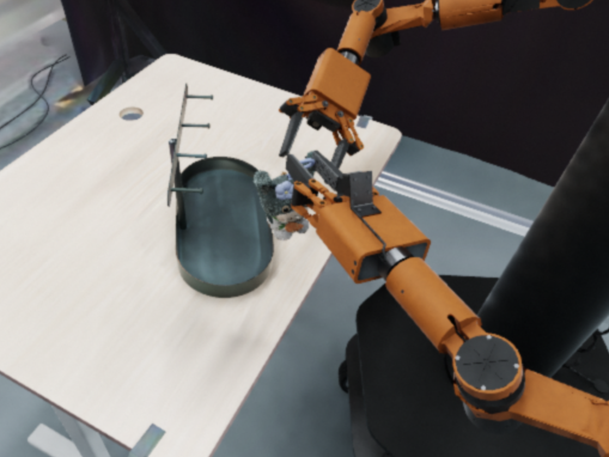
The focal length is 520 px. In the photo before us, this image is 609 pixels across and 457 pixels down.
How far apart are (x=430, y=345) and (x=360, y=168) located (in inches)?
14.92

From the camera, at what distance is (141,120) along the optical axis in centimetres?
105.7

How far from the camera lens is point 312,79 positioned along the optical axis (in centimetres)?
79.4

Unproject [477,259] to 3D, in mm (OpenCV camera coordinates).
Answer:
(578, 103, 1775)

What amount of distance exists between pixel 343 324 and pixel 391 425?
61.7cm

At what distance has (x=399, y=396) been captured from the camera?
966 mm

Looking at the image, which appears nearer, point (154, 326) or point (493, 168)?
point (154, 326)

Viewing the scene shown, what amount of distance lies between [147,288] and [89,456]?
492 mm

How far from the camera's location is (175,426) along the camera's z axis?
633mm

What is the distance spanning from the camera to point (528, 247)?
0.773m

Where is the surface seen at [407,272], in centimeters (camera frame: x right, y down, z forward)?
(9.3, 4.0, 47.6)

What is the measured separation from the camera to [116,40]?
2.018 m

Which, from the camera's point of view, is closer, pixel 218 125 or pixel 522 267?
pixel 522 267

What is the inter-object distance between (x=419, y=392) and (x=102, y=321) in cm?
58.7

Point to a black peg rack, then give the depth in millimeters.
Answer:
[219, 237], 855 millimeters

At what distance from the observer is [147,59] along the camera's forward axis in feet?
8.078

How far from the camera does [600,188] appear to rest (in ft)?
2.083

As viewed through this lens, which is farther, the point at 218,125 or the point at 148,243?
the point at 218,125
